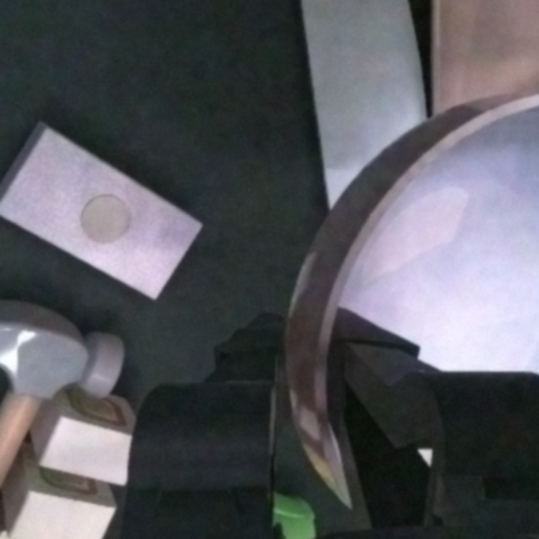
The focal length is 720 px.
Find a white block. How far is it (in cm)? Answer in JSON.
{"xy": [48, 184], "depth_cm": 25.9}
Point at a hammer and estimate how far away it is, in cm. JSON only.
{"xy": [34, 351], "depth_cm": 26.8}
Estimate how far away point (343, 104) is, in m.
0.310
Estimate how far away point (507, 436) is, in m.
0.096
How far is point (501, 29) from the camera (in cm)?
33.2
